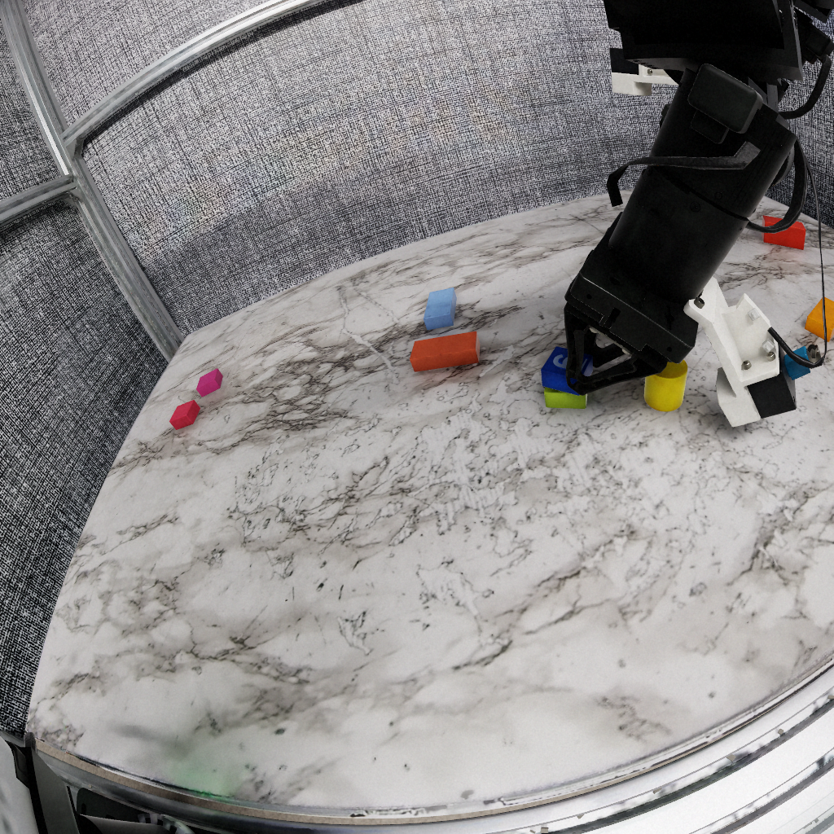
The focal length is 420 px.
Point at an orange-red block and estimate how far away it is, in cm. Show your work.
Pixel: (466, 354)
Edge pixels: (410, 356), (479, 346)
Size in the image = √((479 - 410)² + (356 - 346)²) = 70 px
Physical size ≈ 6.2 cm
Depth = focal length × physical size / size in the image = 420 × 6.2 / 70 = 37.2 cm
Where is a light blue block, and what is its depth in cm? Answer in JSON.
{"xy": [444, 310], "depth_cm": 41.4}
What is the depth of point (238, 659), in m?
0.215
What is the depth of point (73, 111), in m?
0.410
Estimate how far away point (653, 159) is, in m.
0.129
